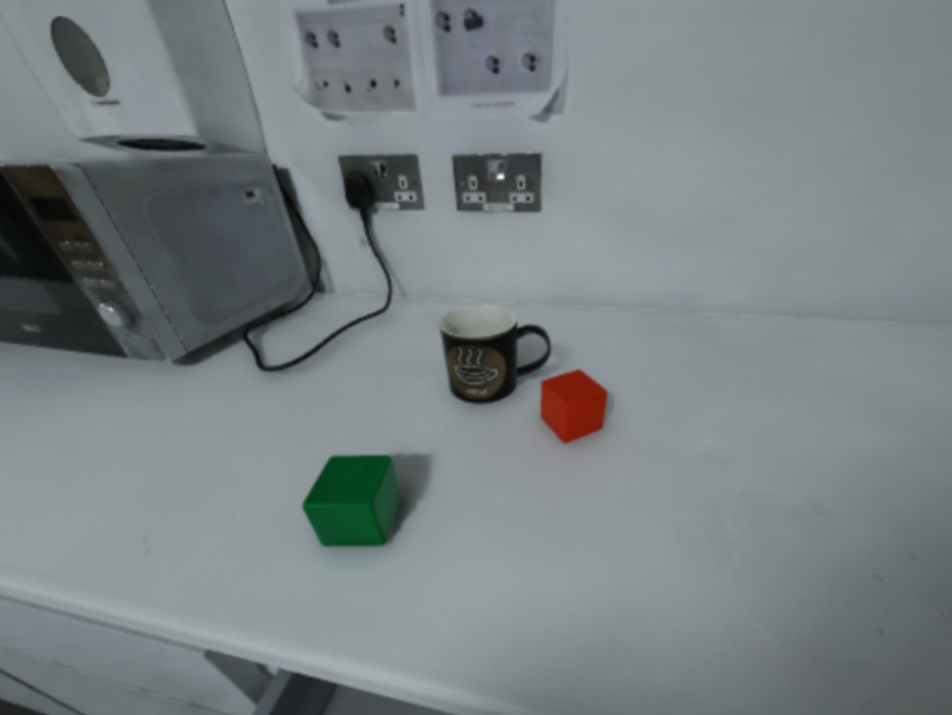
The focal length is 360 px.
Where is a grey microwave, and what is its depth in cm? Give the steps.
Location: (44, 280)
Edges: (117, 157), (121, 357)
Span in the image = sqrt((121 - 117)**2 + (357 - 157)**2) = 200 px
True span ~ 26.2 cm
Distance from the camera = focal length * true span / span in the image = 360 * 26.2 / 200 = 47.2 cm
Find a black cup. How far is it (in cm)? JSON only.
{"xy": [474, 375], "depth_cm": 41.0}
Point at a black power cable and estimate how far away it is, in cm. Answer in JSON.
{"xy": [359, 196], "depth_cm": 62.8}
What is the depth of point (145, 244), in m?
0.454
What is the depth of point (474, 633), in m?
0.231
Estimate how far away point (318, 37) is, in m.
0.539
